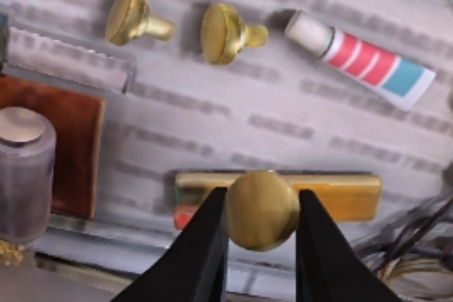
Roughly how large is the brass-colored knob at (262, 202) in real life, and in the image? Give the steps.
Physical span ~ 1.7 cm
Edges: (260, 251), (264, 169)
Span in the image = sqrt((264 - 260)**2 + (251 - 169)**2) = 82 px
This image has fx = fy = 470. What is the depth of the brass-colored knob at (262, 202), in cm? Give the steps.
Depth = focal length * physical span / span in the image = 470 * 1.7 / 82 = 9.7 cm
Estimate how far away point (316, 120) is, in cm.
16.3
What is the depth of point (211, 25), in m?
0.132
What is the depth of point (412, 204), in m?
0.185
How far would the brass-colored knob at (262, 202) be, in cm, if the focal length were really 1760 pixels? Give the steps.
Depth = focal length * physical span / span in the image = 1760 * 1.7 / 82 = 36.5 cm
